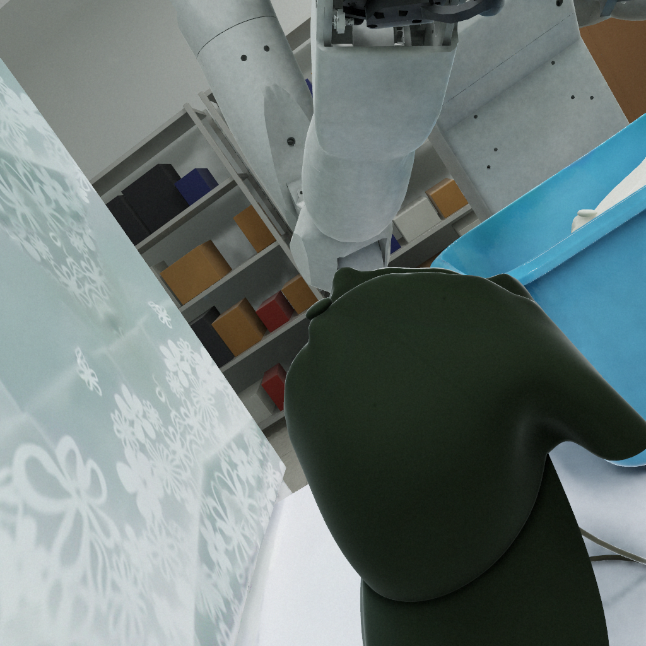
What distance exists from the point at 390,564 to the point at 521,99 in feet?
2.013

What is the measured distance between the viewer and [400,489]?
245 mm

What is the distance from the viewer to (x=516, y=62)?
2.278 ft

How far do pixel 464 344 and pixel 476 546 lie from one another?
3.27 inches

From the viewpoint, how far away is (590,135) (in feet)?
2.374

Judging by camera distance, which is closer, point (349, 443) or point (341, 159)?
point (349, 443)

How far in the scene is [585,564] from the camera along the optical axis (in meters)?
0.270

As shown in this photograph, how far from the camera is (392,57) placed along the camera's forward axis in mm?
399

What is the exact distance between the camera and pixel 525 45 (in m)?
0.683

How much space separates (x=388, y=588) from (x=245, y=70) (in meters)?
0.632

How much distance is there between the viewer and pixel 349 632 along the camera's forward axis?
0.491 metres

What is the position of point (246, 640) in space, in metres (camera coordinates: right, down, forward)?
(-0.070, 0.291, 0.569)

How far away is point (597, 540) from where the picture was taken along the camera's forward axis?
0.353 meters

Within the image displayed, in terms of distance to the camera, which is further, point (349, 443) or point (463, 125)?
point (463, 125)

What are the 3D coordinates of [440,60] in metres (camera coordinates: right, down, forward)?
(0.076, -0.170, 0.403)

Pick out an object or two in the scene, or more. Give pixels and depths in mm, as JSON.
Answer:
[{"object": "thin curved strip", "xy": [638, 559], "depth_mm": 363}]

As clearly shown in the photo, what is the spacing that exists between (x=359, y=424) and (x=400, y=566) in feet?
0.210

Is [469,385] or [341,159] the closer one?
[469,385]
